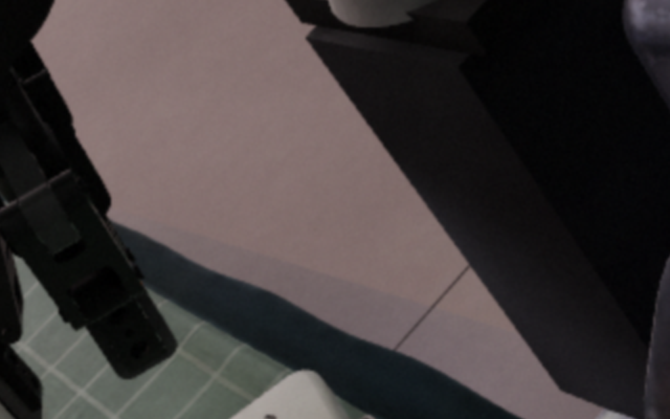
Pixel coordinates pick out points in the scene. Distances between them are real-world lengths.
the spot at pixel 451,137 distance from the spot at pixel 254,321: 0.197m
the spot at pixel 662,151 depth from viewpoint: 1.031m
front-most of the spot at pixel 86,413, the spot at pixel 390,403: the spot at pixel 390,403
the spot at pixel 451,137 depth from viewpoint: 1.016m
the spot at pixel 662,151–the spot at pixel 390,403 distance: 0.319m
